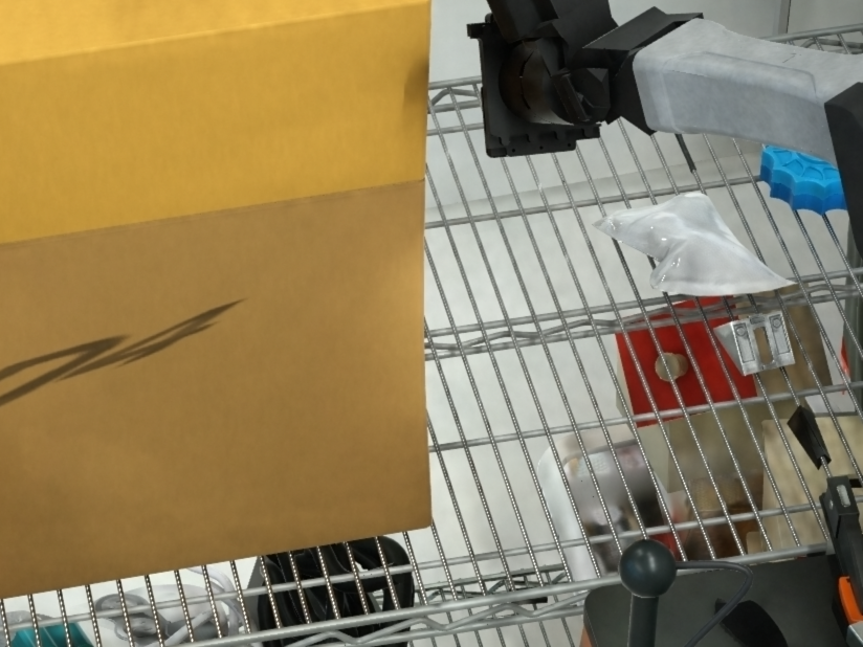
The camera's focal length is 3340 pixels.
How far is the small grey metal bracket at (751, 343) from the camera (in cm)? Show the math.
True span ≈ 4.4 cm
Opposite edges: (726, 350), (787, 335)
Apparent span = √((787 − 726)² + (350 − 335)²) = 63 px
Distance from the camera = focal length × true span / apparent span = 3340 × 4.4 / 63 = 233.3 cm
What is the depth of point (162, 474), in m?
2.21
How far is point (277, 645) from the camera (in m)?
2.78
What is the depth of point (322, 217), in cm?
207.5
